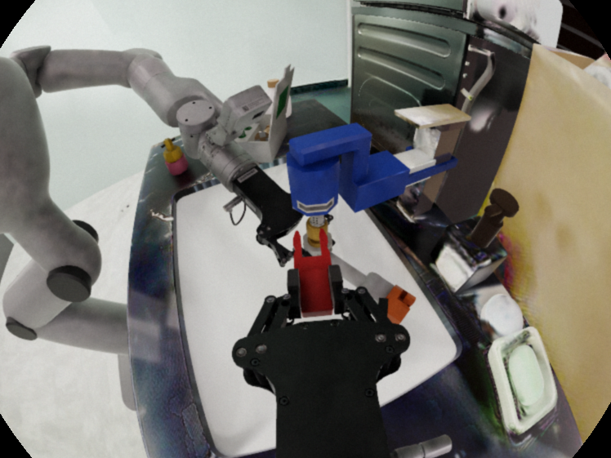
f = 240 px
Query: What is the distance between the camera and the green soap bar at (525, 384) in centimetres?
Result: 14.9 cm
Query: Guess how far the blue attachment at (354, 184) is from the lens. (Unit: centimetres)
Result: 22.6 cm
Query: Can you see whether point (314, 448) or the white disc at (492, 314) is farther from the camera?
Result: The white disc at (492, 314)
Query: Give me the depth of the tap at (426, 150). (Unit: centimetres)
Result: 26.2 cm
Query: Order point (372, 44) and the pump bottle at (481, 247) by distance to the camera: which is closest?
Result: The pump bottle at (481, 247)
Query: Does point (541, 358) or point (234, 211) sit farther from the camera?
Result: Point (234, 211)
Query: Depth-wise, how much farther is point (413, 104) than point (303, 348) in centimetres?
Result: 47.4 cm
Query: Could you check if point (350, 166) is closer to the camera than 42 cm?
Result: Yes
